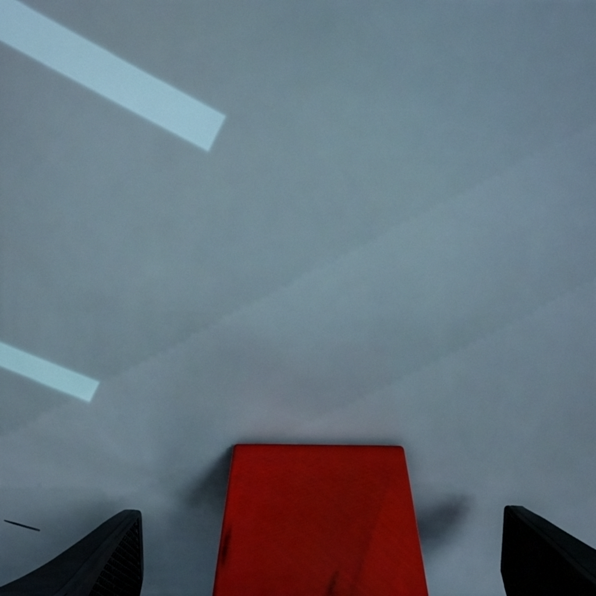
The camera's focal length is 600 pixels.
Distance from the end of the fingers to the surface at (209, 517), please. -> 0.043 m
What's the sideways correction so the jaws line up with the surface at (195, 500)? -> left 0.039 m
How far left/right must the TCP travel to sit in line with the surface at (33, 533)? -> left 0.095 m
How much reach is still needed along the approach axis to get level with the surface at (195, 500)? -> 0.021 m
Tell me how far into the scene the surface at (33, 533) sits, measured from the camera. -> 0.201 m
